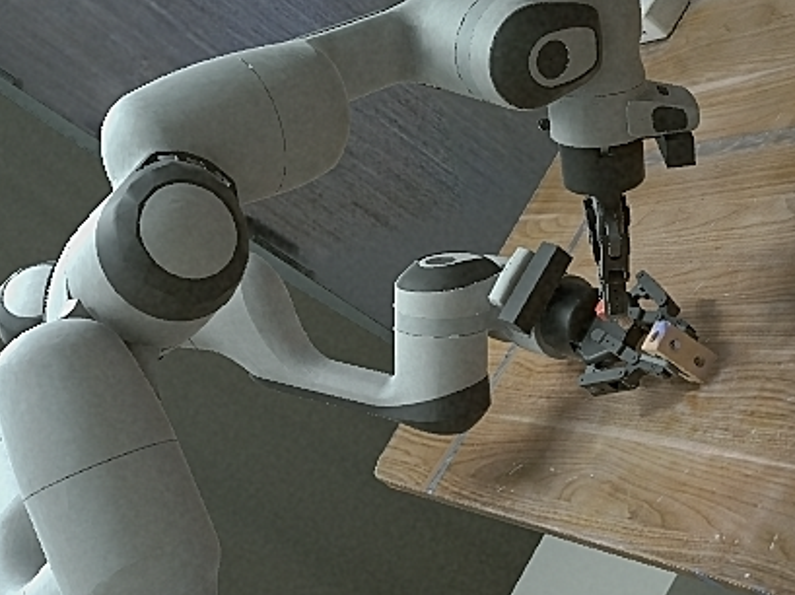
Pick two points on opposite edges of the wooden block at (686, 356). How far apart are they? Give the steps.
Actual span ≈ 6.7 cm
Edges: (651, 332), (709, 372)
Span in the image = √((709 − 651)² + (372 − 332)²) = 70 px
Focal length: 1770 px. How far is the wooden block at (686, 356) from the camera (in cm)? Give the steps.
Depth = focal length × actual span ÷ span in the image = 1770 × 6.7 ÷ 70 = 169.4 cm
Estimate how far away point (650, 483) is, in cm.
165.7
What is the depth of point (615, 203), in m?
1.57
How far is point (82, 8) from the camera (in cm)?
326.5
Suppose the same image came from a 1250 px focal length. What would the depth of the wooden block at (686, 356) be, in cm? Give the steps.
Depth = focal length × actual span ÷ span in the image = 1250 × 6.7 ÷ 70 = 119.6 cm
